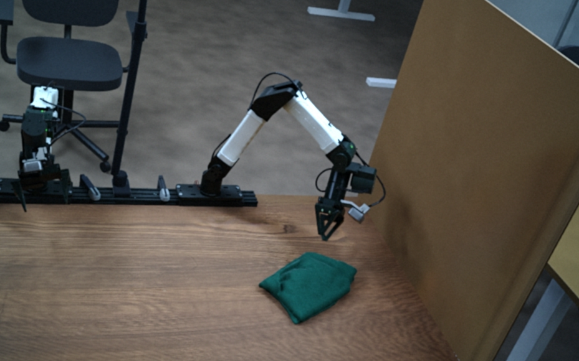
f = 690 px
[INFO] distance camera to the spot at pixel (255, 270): 1.91 metres
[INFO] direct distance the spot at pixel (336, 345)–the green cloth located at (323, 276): 0.20 metres
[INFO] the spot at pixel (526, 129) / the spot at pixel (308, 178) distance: 2.29 metres
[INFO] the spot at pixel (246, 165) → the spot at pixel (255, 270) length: 1.91 metres
